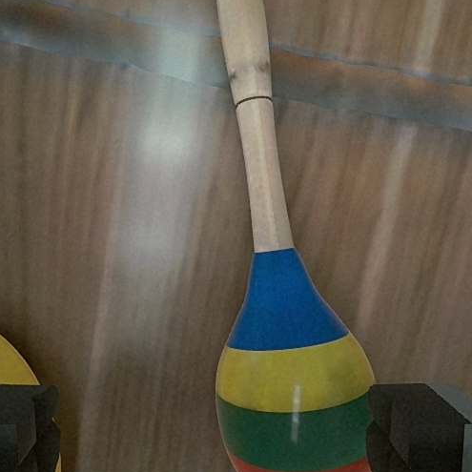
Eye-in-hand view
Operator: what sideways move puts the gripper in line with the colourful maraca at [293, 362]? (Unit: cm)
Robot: 2.4cm right
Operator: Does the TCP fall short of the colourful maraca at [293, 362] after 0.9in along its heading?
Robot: yes
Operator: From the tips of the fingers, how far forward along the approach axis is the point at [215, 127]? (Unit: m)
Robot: 0.090m
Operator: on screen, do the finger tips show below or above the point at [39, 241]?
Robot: below
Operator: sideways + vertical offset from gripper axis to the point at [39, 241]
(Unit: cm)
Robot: 7.1cm left, 2.5cm up
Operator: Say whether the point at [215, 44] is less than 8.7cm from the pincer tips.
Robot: no
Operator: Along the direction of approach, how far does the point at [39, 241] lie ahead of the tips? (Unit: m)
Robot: 0.091m
